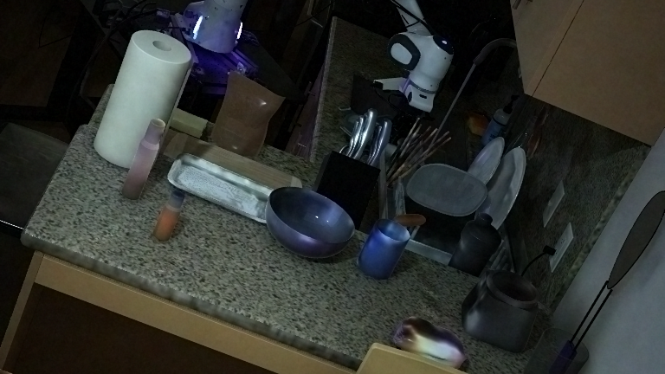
Check whether the distance from the camera to the blue cylindrical container at 385,259 is below 510 centimeters. (yes/no) -> yes
What's nearer the camera in this picture, point 158,134 or point 573,140? -> point 158,134
What's the distance from my viewpoint to point 155,293? -> about 266 centimeters
Find the distance between the bowl at 322,221 and the camera. -> about 306 centimeters
Please tell me the depth of point 444,62 as seen from the camera. -> about 361 centimeters
between point 95,368 and point 584,3 which is further from camera -> point 95,368
